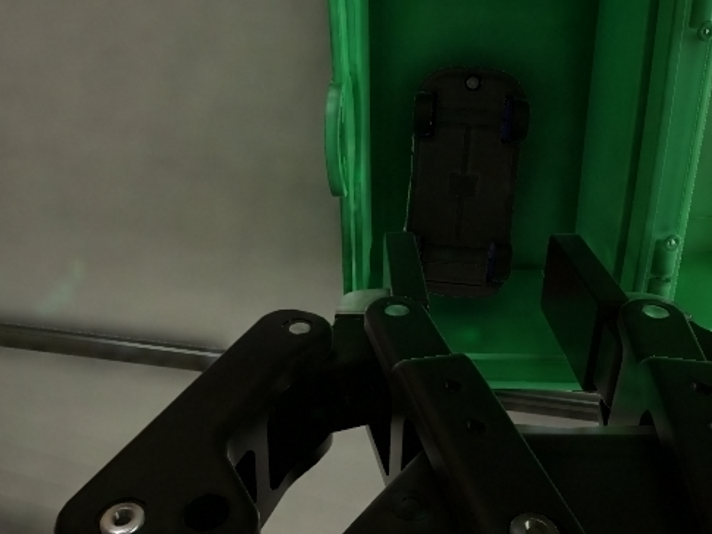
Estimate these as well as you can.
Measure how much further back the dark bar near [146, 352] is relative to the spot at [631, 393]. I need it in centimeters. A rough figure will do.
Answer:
15
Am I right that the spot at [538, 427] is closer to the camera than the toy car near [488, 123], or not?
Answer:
yep
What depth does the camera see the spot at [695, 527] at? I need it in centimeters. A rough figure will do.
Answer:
8
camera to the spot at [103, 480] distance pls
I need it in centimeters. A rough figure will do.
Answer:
8
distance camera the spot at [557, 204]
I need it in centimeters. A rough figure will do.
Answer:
22
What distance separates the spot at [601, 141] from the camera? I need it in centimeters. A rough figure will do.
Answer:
19
